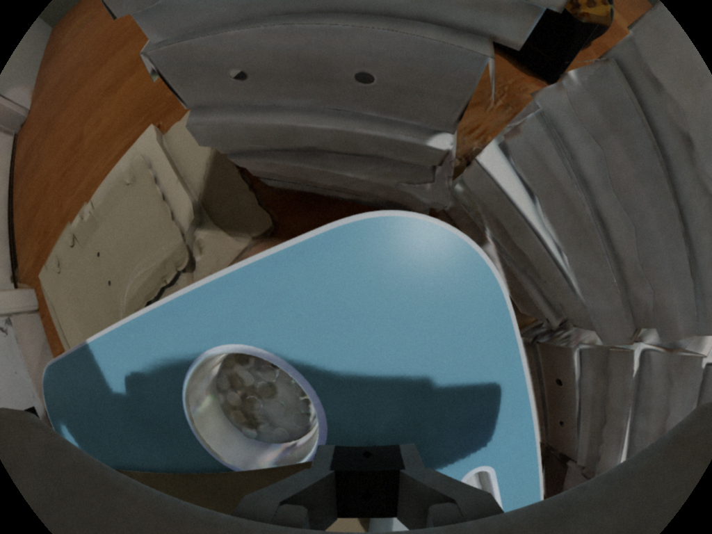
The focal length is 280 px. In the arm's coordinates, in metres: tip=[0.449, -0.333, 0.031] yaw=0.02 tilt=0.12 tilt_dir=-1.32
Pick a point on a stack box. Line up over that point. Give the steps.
Stack box: at (519, 217)
Where the gripper would land: (363, 402)
Error right in the image ≈ 0.129 m
Error up in the image ≈ 0.102 m
Image right, in the arm's axes = (cos(yaw), sin(yaw)) = (cos(0.02), sin(0.02)) = (1.000, 0.020)
Image up, in the arm's axes = (-sin(yaw), cos(yaw)) = (-0.020, 1.000)
Move = error right × image right + error up × image up = 0.129 × (1.000, 0.020) + 0.102 × (-0.020, 1.000) = (0.127, 0.105) m
New position = tip + move = (0.449, -0.333) + (0.127, 0.105) = (0.576, -0.228) m
Distance to move = √(0.127² + 0.105²) = 0.165 m
Lined up to begin with (within 0.02 m)? 0.165 ≥ 0.02, so no
